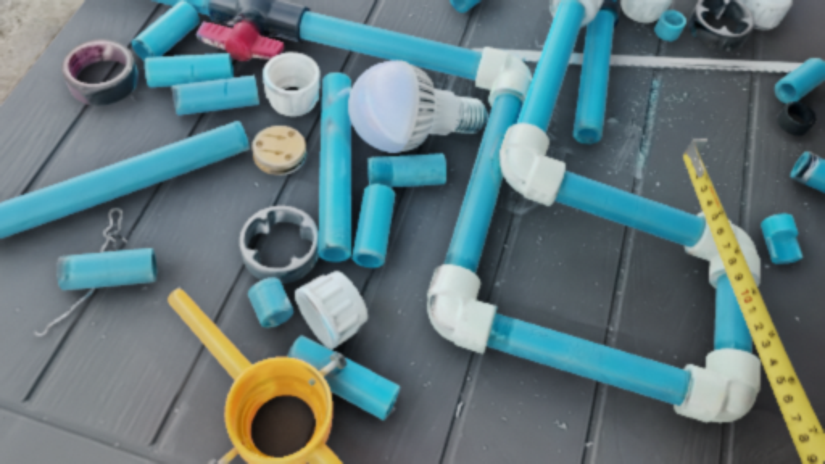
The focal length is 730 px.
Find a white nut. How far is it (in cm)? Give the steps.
Pixel: (329, 308)
Edges: (314, 279), (351, 335)
Size in the image = √((351 - 314)² + (335 - 279)²) = 67 px
True size ≈ 3.9 cm
Depth = focal length · true size / size in the image = 730 · 3.9 / 67 = 42.5 cm
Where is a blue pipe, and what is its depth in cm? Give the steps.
Pixel: (371, 400)
Edges: (352, 402), (369, 370)
Size in the image = √((369 - 352)² + (402 - 370)²) = 36 px
True size ≈ 2.0 cm
Depth = focal length · true size / size in the image = 730 · 2.0 / 36 = 40.6 cm
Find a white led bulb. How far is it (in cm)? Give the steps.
Pixel: (403, 107)
Edges: (394, 152), (431, 81)
Size in the image = √((431 - 394)² + (152 - 81)²) = 80 px
True size ≈ 5.5 cm
Depth = focal length · true size / size in the image = 730 · 5.5 / 80 = 50.2 cm
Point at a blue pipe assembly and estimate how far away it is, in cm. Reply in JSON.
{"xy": [503, 155], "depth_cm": 48.3}
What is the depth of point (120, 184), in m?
0.477
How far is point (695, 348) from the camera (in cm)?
46.9
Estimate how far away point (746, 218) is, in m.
0.526
